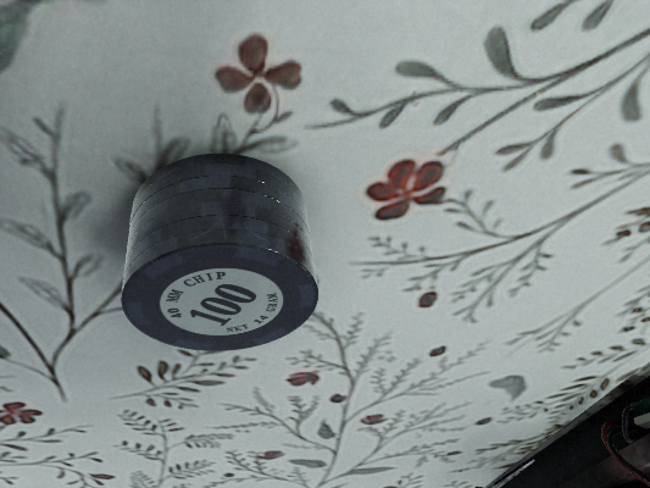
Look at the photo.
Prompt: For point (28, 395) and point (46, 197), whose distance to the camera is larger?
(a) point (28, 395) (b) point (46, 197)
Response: a

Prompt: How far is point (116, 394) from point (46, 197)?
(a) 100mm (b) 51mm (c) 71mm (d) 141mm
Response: a

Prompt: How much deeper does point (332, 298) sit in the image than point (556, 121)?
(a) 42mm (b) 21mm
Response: a

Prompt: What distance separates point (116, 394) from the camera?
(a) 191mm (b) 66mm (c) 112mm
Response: a

